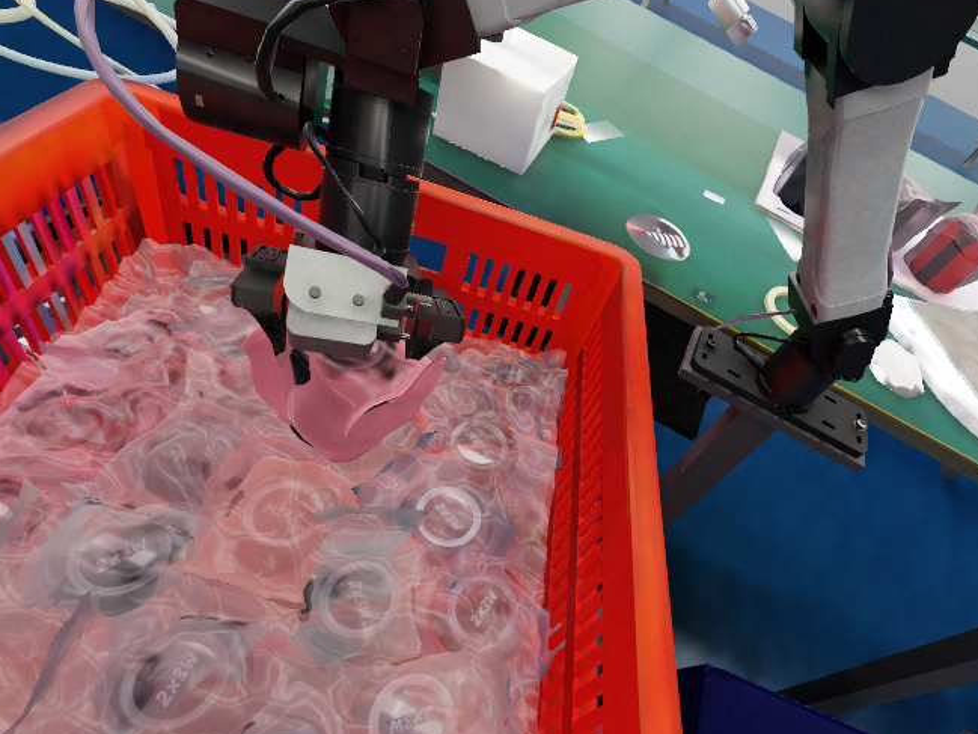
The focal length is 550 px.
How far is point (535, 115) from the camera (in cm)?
66.2
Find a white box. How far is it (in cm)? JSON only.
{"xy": [520, 73], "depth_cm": 65.2}
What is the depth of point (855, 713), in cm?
122.3
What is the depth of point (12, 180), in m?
0.362
